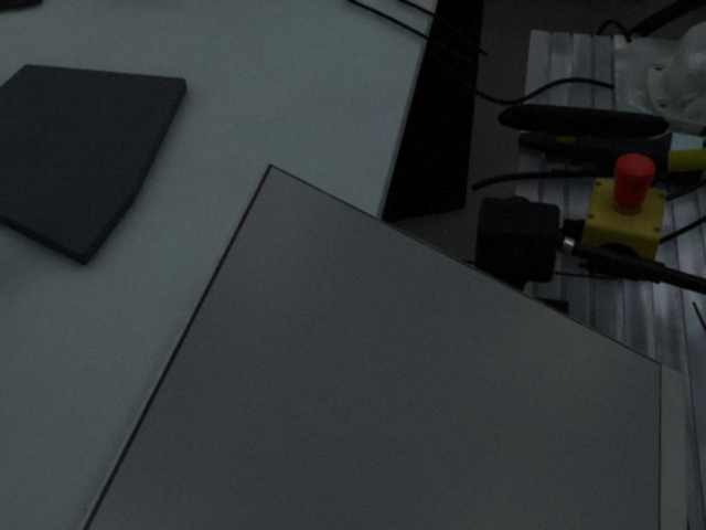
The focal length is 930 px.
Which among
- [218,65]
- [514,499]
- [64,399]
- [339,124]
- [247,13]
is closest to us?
[514,499]

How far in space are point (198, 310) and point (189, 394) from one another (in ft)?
0.190

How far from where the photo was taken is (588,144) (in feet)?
3.170

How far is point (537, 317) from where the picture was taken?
0.666 metres

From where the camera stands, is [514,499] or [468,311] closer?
[514,499]

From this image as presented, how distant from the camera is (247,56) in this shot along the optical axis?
104.6 centimetres

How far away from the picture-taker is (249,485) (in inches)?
19.42

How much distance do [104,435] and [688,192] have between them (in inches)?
23.98

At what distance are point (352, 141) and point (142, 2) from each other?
1.293 ft

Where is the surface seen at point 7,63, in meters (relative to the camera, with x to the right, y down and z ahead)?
(-0.387, -0.225, 1.041)

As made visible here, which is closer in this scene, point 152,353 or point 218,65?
point 152,353

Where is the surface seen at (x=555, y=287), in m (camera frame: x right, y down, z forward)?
(0.185, 0.021, 0.851)

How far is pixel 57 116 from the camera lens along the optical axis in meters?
0.934

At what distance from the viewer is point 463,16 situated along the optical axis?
1.729m

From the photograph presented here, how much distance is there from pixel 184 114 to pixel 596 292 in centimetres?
45.0

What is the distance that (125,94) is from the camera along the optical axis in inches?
37.88

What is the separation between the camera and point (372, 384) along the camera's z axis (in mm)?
568
